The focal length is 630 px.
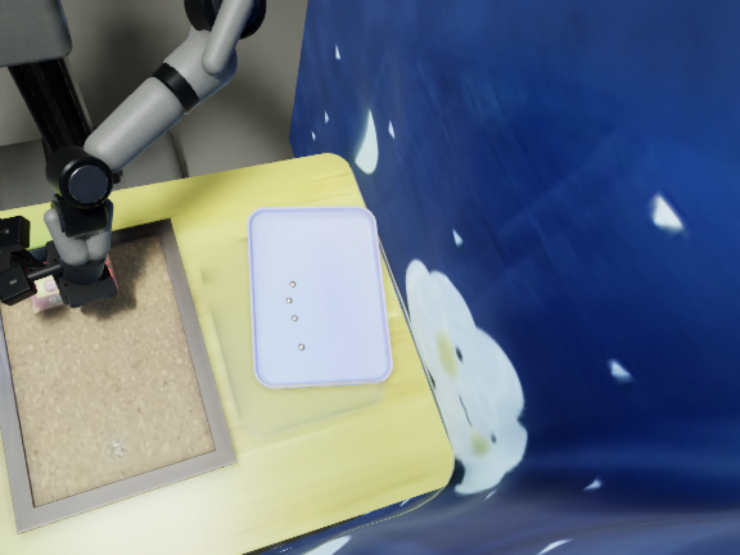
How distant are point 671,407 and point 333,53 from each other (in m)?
0.758

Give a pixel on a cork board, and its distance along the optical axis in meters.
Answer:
(118, 384), 0.919 meters

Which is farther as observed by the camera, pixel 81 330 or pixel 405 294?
pixel 405 294

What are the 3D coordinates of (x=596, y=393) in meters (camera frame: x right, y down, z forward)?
(0.219, 0.113, 0.629)

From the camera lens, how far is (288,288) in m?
1.028

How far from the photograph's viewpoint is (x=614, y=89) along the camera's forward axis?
48.2 centimetres

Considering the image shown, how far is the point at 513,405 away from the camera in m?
0.775

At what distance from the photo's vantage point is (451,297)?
2.828 ft

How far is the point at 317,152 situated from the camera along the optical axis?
1288mm

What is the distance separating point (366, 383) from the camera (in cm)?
98.8

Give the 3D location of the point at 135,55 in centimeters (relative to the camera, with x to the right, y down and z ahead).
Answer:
(-74.7, -70.6, 198.0)

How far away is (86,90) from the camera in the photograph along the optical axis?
1.904 metres

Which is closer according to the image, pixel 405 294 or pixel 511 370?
pixel 511 370

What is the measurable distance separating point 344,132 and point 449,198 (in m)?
0.385

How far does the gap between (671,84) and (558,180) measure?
6.20 inches

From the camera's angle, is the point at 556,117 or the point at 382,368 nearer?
the point at 556,117

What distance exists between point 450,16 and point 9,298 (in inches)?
25.00

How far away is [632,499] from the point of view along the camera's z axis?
0.546 m

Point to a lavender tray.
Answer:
[355, 335]
